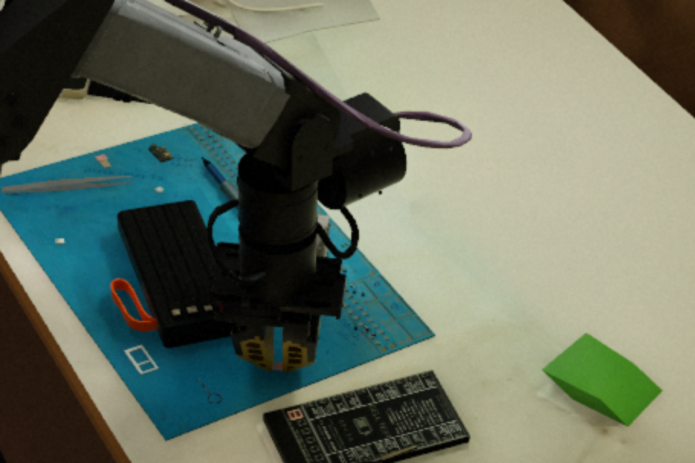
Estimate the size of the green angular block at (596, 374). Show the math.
True size ≈ 8.3 cm
Edges: (567, 348), (639, 414)
Size in pixels = √((639 − 567)² + (414 − 348)²) = 98 px
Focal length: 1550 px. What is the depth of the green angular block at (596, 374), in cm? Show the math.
Depth = focal length × true size / size in pixels = 1550 × 8.3 / 98 = 131.3 cm
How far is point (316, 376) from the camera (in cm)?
126.0
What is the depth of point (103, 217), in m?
1.35
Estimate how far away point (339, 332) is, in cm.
129.9
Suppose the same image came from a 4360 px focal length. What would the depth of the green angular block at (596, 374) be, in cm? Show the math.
Depth = focal length × true size / size in pixels = 4360 × 8.3 / 98 = 369.3 cm
